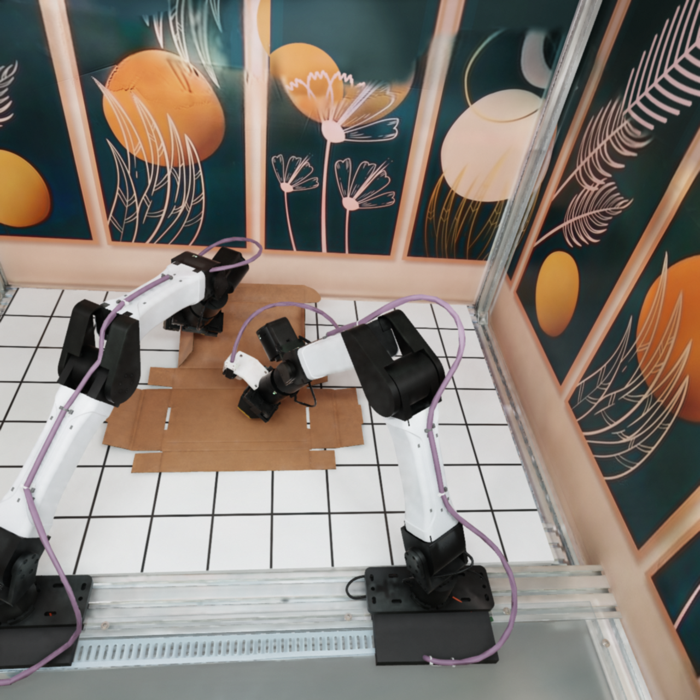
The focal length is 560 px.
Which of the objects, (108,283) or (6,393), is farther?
(108,283)

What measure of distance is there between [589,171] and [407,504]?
0.708 meters

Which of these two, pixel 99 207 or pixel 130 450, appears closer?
pixel 130 450

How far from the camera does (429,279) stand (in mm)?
1456

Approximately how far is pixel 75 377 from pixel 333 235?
0.729 m

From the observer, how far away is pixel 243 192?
1.244m

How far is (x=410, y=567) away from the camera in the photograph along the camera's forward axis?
0.806 m

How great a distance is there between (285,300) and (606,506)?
0.765 metres

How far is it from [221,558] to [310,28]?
94.6cm

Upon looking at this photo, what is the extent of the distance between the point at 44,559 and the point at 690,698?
95.4 centimetres

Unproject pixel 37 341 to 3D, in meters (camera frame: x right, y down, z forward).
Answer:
(-0.669, -0.018, 1.199)

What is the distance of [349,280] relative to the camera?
4.715 feet

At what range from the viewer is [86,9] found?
38.66 inches

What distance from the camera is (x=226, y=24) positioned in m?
1.015

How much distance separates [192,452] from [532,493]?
2.208ft

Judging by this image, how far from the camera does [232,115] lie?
1.127 metres

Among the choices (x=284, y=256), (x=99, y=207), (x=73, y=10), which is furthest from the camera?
(x=284, y=256)

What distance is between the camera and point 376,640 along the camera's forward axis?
82.4cm

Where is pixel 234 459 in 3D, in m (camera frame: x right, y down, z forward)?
(-0.213, 0.203, 1.039)

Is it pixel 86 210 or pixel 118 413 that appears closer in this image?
pixel 118 413

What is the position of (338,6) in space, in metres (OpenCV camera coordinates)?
(-0.021, -0.619, 1.010)

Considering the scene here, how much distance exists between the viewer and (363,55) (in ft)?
3.511

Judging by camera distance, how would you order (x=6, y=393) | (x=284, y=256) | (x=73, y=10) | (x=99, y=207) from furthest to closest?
(x=284, y=256)
(x=99, y=207)
(x=6, y=393)
(x=73, y=10)
